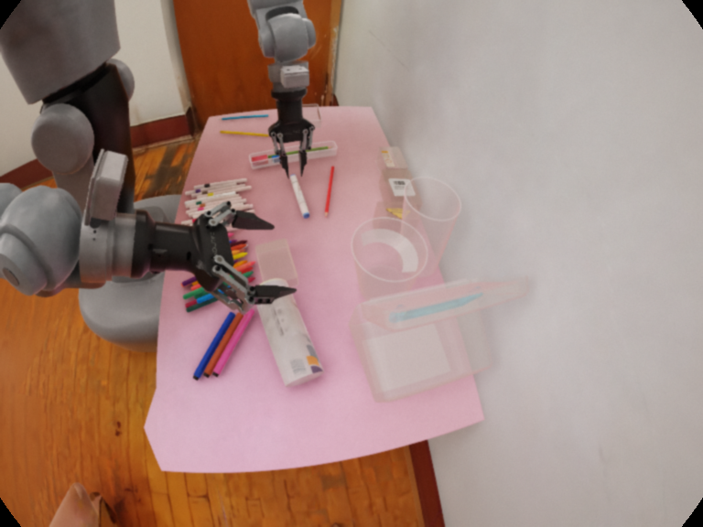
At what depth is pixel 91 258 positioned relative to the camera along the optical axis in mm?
177

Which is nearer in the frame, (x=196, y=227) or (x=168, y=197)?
(x=196, y=227)

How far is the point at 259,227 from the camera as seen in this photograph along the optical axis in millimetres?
375

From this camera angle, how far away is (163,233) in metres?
0.238

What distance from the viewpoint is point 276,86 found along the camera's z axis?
44.8 centimetres

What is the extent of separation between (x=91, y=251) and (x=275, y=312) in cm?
27.8

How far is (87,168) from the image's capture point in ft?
1.249

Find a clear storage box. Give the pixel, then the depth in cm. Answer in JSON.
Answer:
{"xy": [401, 327], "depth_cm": 26.0}

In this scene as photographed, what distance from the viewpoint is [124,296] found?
2.222 ft

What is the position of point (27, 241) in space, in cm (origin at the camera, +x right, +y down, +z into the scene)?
(-25.4, -1.7, 12.4)

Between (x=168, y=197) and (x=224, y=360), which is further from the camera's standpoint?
(x=168, y=197)

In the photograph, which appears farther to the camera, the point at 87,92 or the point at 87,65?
the point at 87,92

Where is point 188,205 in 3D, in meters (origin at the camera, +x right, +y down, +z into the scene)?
(-0.368, -0.131, 0.577)

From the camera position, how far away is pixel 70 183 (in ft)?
1.269

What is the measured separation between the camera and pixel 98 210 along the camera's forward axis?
0.165 metres

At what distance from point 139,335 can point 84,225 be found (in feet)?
2.202

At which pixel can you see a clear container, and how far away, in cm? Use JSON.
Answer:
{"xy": [374, 247], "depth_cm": 51.1}

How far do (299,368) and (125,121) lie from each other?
60.9 cm

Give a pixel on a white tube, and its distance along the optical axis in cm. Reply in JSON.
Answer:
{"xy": [282, 329], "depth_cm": 40.6}

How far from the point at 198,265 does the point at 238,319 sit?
0.216m
